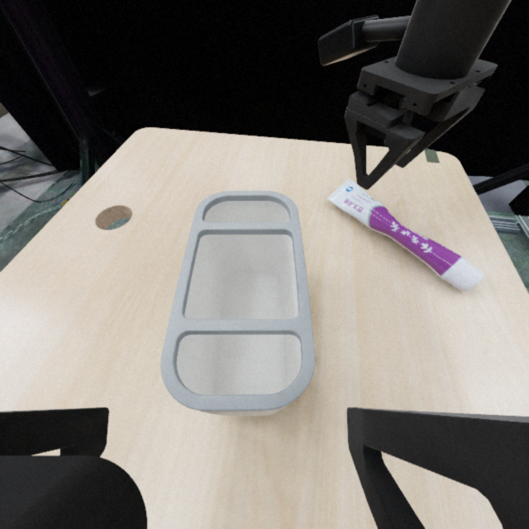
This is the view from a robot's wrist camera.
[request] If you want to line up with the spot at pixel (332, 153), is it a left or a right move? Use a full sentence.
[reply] To grasp the spot at pixel (332, 153), the jaws have to slide right.
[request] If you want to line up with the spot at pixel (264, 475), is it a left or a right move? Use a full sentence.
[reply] To grasp the spot at pixel (264, 475), the jaws have to slide right.
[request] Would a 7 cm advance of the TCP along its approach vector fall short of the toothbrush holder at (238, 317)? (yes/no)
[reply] yes
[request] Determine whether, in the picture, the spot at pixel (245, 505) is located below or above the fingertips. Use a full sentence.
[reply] In the picture, the spot at pixel (245, 505) is below the fingertips.
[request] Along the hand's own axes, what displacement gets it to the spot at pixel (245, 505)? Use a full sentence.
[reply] Using the gripper's own axes, the move from the fingertips to the spot at pixel (245, 505) is 0.1 cm to the right, 9.7 cm down and 9.4 cm forward.
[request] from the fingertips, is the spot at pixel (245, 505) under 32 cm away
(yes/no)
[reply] yes
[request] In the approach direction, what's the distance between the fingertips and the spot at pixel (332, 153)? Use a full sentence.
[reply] Only counting the approach direction, the spot at pixel (332, 153) is forward of the fingertip plane by 30.4 cm.
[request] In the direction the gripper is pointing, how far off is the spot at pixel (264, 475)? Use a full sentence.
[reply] Along the gripper's pointing direction, the spot at pixel (264, 475) lies ahead of the fingertips by 10.1 cm.
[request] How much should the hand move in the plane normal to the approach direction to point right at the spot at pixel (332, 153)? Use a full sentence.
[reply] To line the gripper up with the spot at pixel (332, 153) in its own frame, it should move 13.5 cm to the right and 30.3 cm up.
